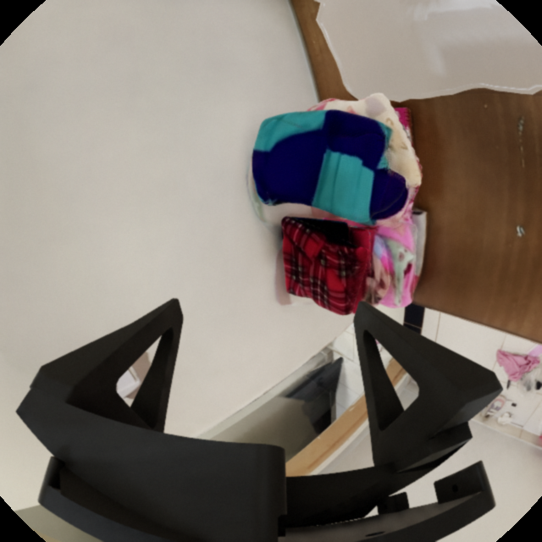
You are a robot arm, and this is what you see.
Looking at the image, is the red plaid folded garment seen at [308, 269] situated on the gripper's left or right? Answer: For the red plaid folded garment seen at [308, 269], it's right.
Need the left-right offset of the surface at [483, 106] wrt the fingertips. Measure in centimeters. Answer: From here, 29.7 cm to the right.
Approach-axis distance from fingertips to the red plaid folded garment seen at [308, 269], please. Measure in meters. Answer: 0.221 m in the pointing direction.
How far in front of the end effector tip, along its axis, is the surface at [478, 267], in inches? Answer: Still 6.4 in.
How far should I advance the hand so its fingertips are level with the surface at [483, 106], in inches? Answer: 7.7 in ahead.
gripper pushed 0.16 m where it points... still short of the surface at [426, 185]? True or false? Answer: True.
